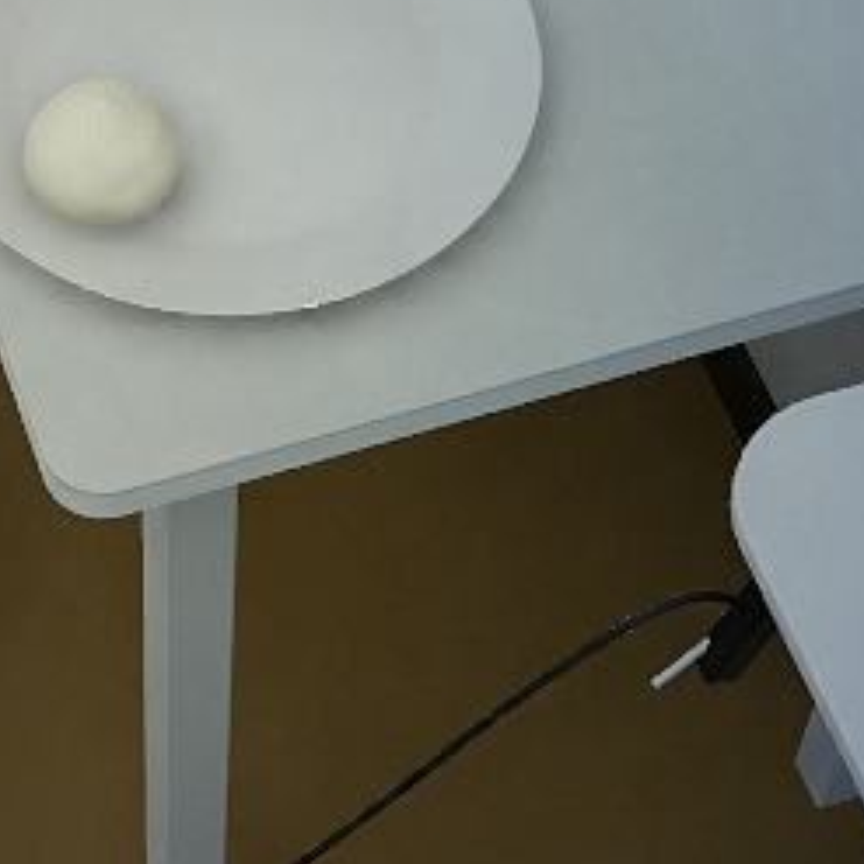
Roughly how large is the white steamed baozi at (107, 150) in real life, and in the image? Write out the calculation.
Physical size ≈ 7.7 cm
Edge pixels: (25, 150), (181, 150)
Size in pixels = 181 - 25 = 156 px
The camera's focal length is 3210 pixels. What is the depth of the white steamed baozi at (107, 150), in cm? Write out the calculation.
Depth = focal length · physical size / size in pixels = 3210 · 7.7 / 156 = 158.4 cm
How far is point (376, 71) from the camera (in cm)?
163.4
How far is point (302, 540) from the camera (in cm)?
234.4
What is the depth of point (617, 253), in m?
1.57
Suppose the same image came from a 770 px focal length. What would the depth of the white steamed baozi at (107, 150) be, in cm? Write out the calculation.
Depth = focal length · physical size / size in pixels = 770 · 7.7 / 156 = 38.0 cm
